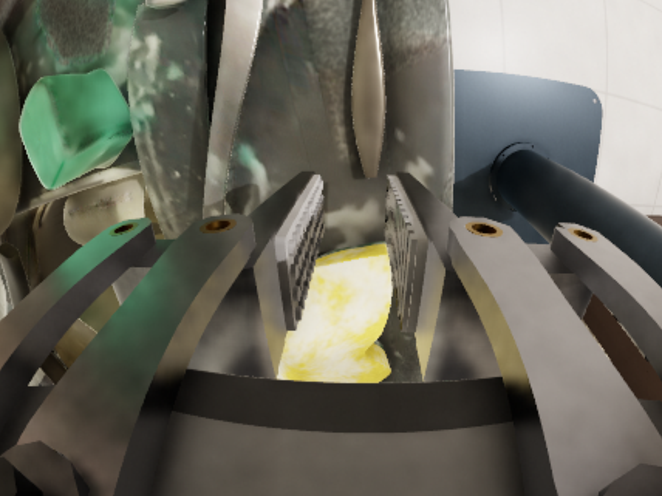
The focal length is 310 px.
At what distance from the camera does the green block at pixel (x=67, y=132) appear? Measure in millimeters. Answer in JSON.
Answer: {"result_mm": 91}
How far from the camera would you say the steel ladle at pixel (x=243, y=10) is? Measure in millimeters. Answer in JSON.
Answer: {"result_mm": 86}
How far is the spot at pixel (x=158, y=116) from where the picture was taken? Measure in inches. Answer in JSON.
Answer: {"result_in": 4.8}
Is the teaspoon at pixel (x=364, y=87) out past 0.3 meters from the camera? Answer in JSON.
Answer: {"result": false}
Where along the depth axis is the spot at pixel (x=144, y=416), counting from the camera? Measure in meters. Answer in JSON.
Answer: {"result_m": 0.017}
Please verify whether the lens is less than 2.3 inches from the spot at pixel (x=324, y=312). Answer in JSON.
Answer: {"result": false}
